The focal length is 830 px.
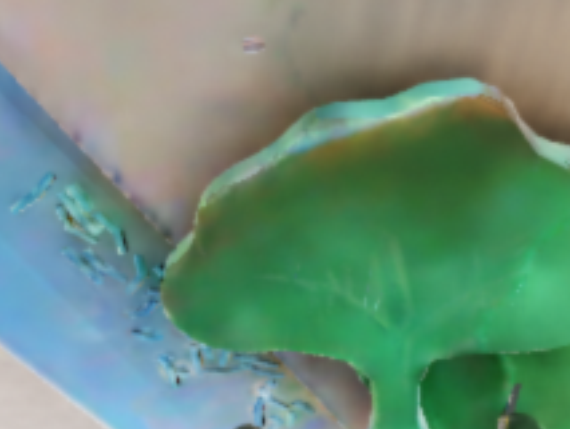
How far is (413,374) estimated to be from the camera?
99 mm

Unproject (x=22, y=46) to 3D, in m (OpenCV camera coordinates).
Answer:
(-0.024, -0.016, 0.078)

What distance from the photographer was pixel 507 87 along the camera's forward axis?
0.085 metres

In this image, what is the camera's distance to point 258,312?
0.095m

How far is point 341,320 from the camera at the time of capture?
95 mm

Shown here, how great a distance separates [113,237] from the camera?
0.105 metres

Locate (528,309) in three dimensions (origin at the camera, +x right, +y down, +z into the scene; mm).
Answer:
(27, 11, 91)

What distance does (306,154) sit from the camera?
82mm

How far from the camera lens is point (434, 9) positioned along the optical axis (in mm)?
78

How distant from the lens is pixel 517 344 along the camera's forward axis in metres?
0.095

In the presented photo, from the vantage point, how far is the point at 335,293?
9.3cm
